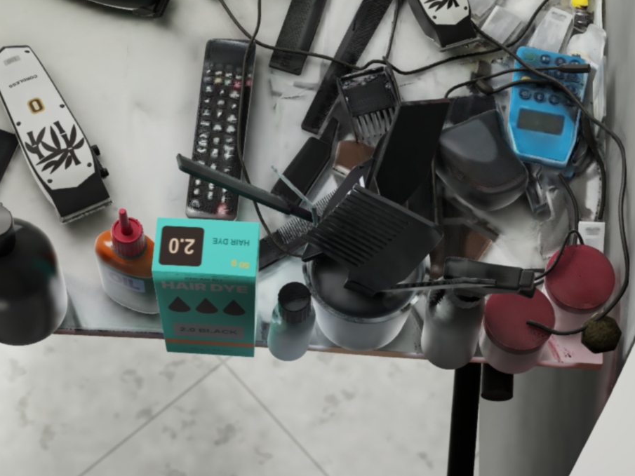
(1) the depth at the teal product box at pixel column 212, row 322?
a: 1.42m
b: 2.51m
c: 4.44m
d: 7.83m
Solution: a
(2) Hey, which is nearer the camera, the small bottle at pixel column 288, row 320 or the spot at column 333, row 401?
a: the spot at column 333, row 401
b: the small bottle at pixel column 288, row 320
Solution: b
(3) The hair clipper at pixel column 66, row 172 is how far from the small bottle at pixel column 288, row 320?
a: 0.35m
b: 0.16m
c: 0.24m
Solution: c
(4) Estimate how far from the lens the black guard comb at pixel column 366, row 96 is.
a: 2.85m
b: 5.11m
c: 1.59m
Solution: c
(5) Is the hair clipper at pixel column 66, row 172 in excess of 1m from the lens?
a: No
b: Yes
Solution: b
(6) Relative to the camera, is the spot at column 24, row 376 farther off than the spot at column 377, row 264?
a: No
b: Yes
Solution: b
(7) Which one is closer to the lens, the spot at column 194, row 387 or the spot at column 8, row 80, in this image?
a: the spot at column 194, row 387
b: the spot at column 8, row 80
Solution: b
